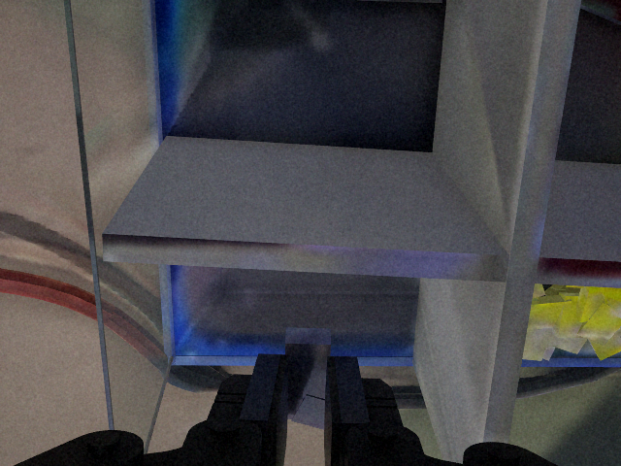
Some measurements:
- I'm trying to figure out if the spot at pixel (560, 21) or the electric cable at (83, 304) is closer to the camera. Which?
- That's the spot at pixel (560, 21).
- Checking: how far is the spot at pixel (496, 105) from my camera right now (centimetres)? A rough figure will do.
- Its depth is about 16 cm.
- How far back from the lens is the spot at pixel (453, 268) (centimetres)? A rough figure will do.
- 15 cm.
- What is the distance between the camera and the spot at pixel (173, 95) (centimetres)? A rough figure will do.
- I'd estimate 22 cm.
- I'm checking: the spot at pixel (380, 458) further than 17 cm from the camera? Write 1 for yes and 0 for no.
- 0
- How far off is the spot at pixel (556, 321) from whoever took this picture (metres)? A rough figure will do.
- About 0.24 m from the camera.
